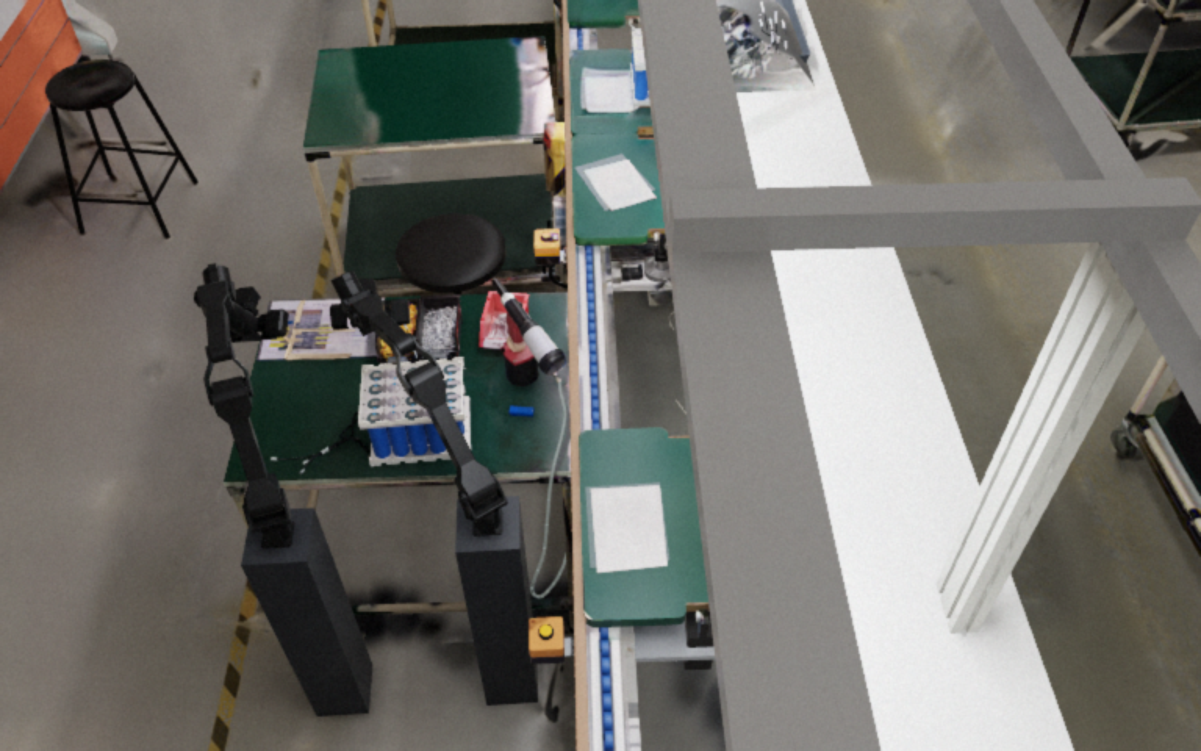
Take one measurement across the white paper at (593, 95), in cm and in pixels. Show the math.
Real span: about 19.2 cm
Edge pixels: (572, 98), (631, 92)
Apparent span = sqrt((631 - 572)^2 + (98 - 92)^2) = 59 px
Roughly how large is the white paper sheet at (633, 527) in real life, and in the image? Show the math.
Real span: about 16.4 cm
Edge pixels: (588, 530), (664, 525)
Apparent span = sqrt((664 - 588)^2 + (530 - 525)^2) = 76 px
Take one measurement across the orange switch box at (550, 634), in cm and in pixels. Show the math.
Real span: about 8.9 cm
Edge pixels: (549, 618), (552, 663)
Apparent span = sqrt((552 - 549)^2 + (663 - 618)^2) = 45 px
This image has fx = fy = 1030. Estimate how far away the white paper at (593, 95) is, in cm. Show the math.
Depth = focal length * real span / apparent span = 1030 * 19.2 / 59 = 335.2 cm
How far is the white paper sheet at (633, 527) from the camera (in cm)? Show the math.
Depth = focal length * real span / apparent span = 1030 * 16.4 / 76 = 222.3 cm
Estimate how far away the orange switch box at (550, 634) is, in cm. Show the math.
Depth = focal length * real span / apparent span = 1030 * 8.9 / 45 = 203.7 cm
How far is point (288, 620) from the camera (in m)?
2.406
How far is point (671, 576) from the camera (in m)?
2.140
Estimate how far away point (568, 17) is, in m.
3.674
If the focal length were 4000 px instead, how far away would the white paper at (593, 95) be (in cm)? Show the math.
Depth = focal length * real span / apparent span = 4000 * 19.2 / 59 = 1301.7 cm
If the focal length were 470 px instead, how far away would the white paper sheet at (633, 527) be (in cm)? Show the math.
Depth = focal length * real span / apparent span = 470 * 16.4 / 76 = 101.4 cm
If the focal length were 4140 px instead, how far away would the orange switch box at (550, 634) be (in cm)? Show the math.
Depth = focal length * real span / apparent span = 4140 * 8.9 / 45 = 818.8 cm
